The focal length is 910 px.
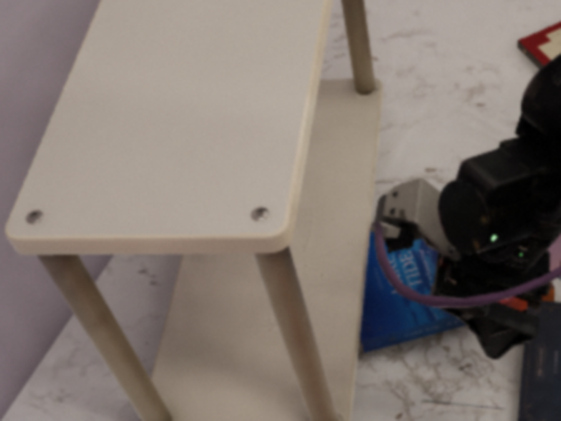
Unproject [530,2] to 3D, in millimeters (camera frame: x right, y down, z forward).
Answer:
(352, -293, 1284)

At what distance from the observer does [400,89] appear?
47.55 inches

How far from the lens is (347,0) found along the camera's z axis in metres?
1.016

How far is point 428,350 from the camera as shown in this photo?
0.925m

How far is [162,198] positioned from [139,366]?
202 millimetres

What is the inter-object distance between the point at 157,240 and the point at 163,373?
0.305 metres

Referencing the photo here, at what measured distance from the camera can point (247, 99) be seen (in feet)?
2.275

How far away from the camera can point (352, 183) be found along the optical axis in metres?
1.012

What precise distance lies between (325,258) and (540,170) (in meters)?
0.335

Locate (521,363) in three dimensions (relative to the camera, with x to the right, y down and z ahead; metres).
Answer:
(0.244, 0.155, 0.893)

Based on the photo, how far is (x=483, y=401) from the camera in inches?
34.31

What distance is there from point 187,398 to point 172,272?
0.231 metres

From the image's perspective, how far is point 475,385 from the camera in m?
0.886

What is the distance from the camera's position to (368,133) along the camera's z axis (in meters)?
1.062

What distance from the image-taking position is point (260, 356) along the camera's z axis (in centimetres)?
87.7

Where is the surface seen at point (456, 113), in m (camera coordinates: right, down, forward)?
(0.225, -0.123, 1.157)

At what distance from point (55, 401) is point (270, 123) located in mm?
460
